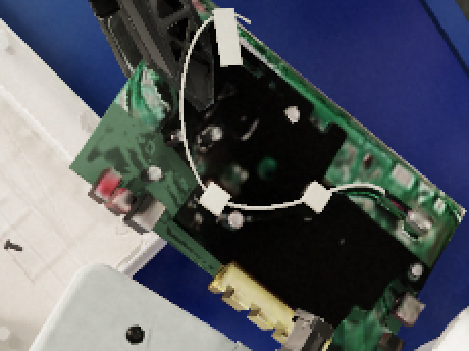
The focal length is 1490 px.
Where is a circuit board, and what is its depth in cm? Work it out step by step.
Position in the image: (366, 264)
Edge pixels: (129, 77), (424, 305)
Span in the image = √((424 - 129)² + (305 - 77)²) = 373 px
Real span ≈ 16.4 cm
Distance = focal length · real span / span in the image = 1490 · 16.4 / 373 = 65.5 cm
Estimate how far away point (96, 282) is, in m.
0.442
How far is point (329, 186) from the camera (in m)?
0.645
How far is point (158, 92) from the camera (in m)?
0.618
